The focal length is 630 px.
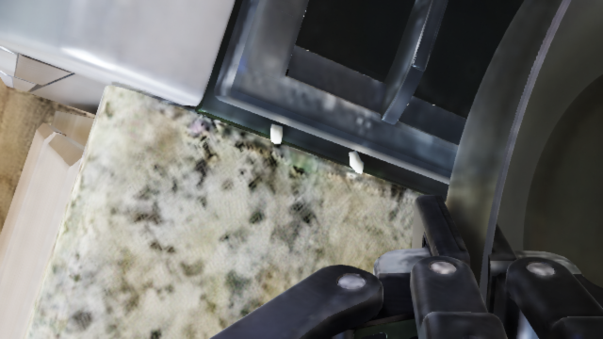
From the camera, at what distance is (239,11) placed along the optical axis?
0.23 meters

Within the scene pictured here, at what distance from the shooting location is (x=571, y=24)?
21.1cm

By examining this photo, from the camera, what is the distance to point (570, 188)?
0.23m

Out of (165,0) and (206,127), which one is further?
(206,127)

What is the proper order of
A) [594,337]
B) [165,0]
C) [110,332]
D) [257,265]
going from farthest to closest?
[257,265] → [110,332] → [165,0] → [594,337]

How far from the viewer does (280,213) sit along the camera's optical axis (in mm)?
253

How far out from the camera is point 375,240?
27.4cm

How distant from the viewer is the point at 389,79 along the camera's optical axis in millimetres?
242

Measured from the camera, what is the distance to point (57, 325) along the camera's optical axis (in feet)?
0.73

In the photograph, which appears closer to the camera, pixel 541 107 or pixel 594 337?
pixel 594 337

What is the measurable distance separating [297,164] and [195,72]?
0.06 metres

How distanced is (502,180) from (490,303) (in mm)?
26

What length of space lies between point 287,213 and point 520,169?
0.09m

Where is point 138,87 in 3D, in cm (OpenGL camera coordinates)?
(-5.7, 2.9, -22.1)

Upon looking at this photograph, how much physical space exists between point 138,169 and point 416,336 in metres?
0.14

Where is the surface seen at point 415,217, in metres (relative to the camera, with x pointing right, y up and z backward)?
(0.029, -0.013, -0.163)

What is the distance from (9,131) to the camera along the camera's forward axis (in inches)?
41.22
